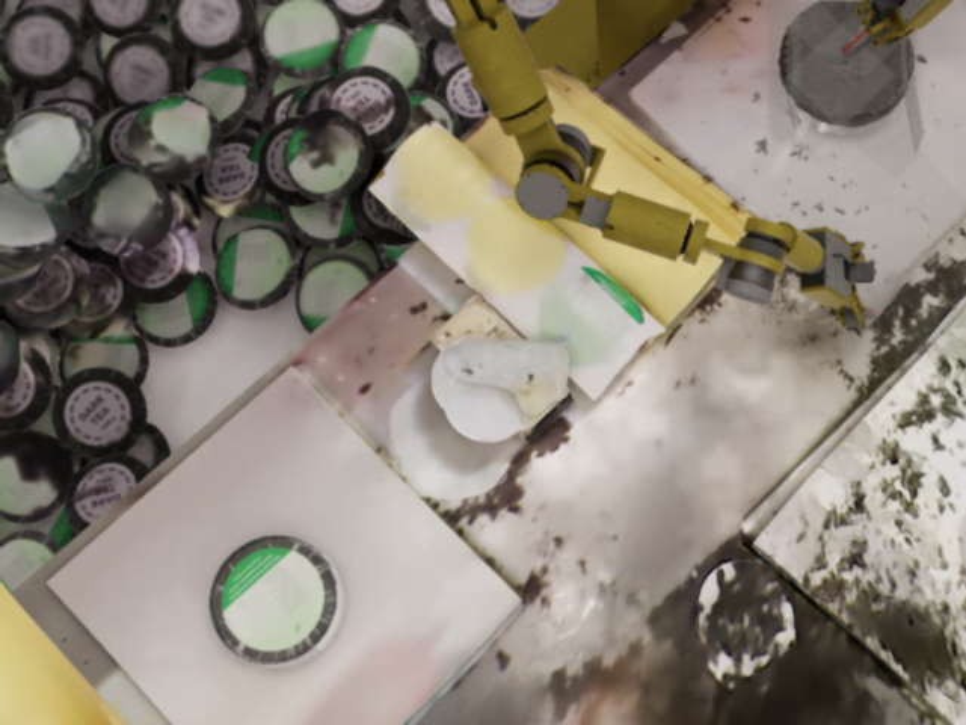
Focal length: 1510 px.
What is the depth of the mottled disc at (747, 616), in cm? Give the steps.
Physical size ≈ 14.8 cm
Opposite edges: (747, 560), (747, 663)
Size in pixels = 663 - 560 = 103 px
Distance = focal length × physical size / size in pixels = 1510 × 14.8 / 103 = 217.0 cm
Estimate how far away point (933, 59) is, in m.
2.431
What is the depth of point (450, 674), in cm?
219.5
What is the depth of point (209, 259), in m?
3.195
